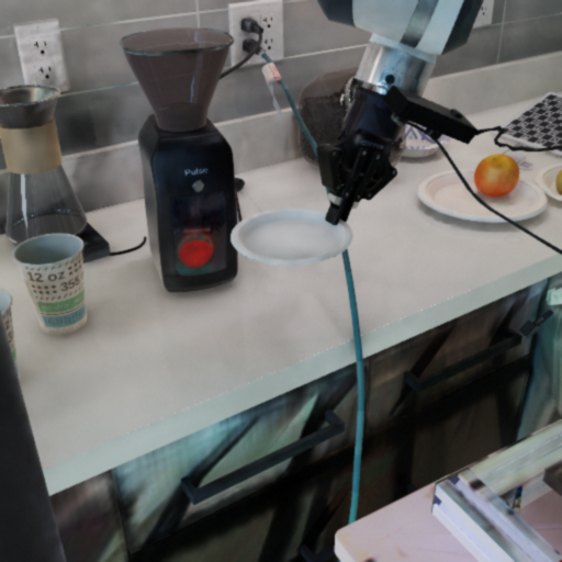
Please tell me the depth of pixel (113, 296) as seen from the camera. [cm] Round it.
101 cm
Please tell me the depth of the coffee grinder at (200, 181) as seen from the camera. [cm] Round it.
93 cm
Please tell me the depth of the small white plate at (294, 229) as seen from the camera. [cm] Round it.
94 cm
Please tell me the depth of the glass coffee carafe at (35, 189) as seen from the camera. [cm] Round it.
106 cm
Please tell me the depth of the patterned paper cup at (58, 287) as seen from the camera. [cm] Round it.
89 cm
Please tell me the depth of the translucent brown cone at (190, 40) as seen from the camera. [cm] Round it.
89 cm
